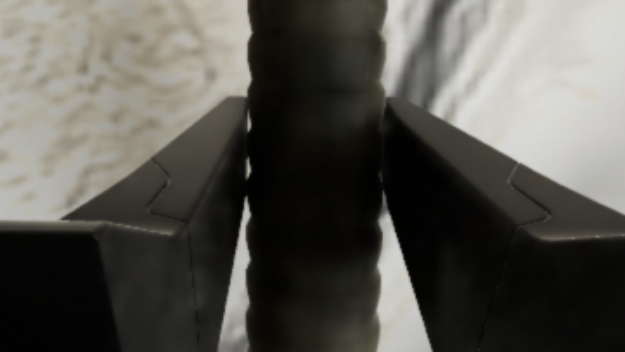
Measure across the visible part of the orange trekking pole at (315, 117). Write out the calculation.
Physical size: about 2.4 cm
Edge pixels: (249, 117), (382, 118)
Size in pixels = sqrt((382 - 249)^2 + (118 - 117)^2) = 133 px
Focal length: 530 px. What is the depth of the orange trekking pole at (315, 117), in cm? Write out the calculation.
Distance = focal length * physical size / size in pixels = 530 * 2.4 / 133 = 9.6 cm
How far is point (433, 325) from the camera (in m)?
0.08
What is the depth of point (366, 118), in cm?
9.5
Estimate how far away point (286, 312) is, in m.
0.10
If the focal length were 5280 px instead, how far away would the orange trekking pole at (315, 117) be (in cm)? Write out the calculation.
Distance = focal length * physical size / size in pixels = 5280 * 2.4 / 133 = 95.3 cm
